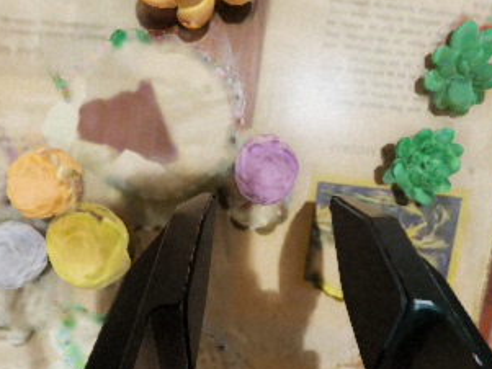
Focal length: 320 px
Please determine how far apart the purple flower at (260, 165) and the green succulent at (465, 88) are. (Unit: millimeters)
about 82 millimeters
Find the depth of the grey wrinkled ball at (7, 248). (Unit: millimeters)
about 121 millimeters
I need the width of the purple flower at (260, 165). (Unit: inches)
about 0.9 inches
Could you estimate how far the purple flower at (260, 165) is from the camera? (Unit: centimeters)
about 11.8 centimeters
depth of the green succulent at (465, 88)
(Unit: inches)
about 4.7 inches
